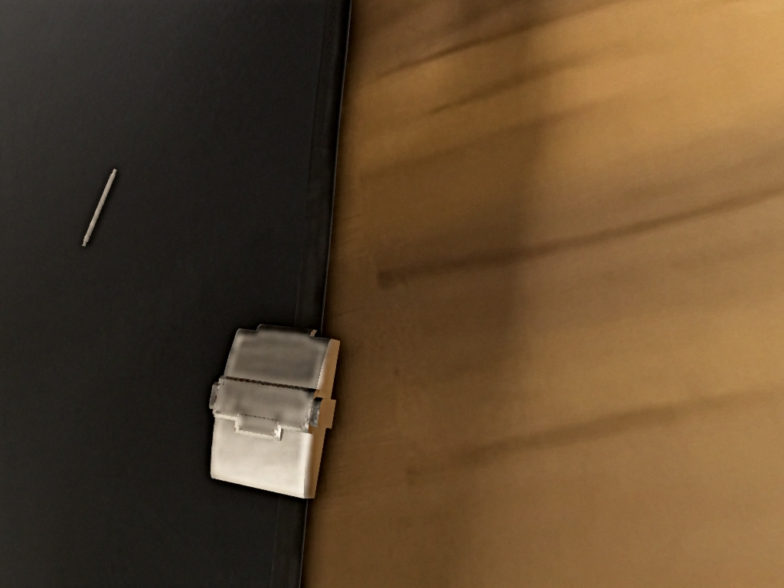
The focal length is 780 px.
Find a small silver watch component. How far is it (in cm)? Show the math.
Pixel: (266, 376)
Opposite edges: (255, 487), (288, 327)
Size in pixels = sqrt((288 - 255)^2 + (487 - 327)^2) = 163 px
True size ≈ 3.0 cm
Depth = focal length * true size / size in pixels = 780 * 3.0 / 163 = 14.4 cm
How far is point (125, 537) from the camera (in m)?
0.160
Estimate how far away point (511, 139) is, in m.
0.142
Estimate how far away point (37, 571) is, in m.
0.169
